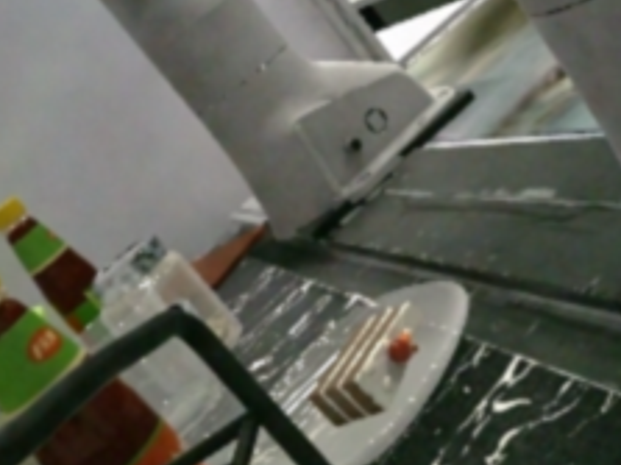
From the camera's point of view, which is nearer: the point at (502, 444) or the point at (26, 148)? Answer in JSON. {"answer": "point at (502, 444)"}
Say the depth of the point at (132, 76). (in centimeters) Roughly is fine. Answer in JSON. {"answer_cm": 119}
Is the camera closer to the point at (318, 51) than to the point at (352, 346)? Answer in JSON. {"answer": false}
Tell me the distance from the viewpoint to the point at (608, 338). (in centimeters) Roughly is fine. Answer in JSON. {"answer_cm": 42}
